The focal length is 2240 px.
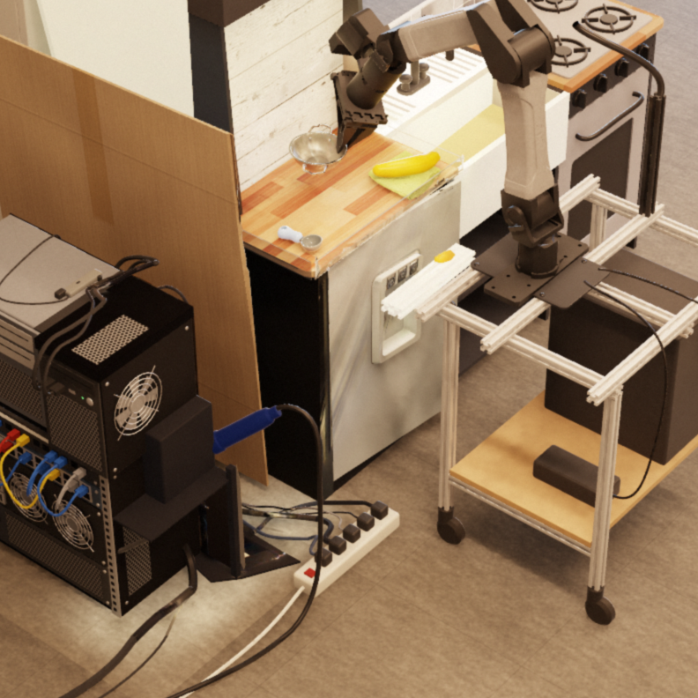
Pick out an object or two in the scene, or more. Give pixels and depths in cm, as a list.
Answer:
- yellow banana [404,167]: 374.4 cm
- silver metal bowl [321,151]: 374.8 cm

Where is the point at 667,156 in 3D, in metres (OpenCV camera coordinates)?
(0.677, -0.409, 4.773)

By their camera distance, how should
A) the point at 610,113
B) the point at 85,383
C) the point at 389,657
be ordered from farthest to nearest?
the point at 610,113 → the point at 389,657 → the point at 85,383

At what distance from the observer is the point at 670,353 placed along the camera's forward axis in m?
3.585

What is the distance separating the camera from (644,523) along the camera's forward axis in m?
3.867

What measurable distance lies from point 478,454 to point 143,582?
1.963ft

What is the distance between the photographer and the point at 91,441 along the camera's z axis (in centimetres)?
345.5

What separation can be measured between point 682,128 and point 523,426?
1.287 meters

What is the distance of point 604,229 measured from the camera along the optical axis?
12.565 ft

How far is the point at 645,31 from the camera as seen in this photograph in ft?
13.620

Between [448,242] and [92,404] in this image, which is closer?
[92,404]

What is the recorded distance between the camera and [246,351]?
3729 mm

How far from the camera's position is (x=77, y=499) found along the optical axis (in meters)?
3.581

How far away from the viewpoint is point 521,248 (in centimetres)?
353.2

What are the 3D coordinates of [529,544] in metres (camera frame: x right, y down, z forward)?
(0.309, 0.334, 3.828)

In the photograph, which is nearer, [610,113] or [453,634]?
[453,634]

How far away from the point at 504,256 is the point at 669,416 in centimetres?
38.1

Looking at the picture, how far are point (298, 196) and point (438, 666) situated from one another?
0.809 meters
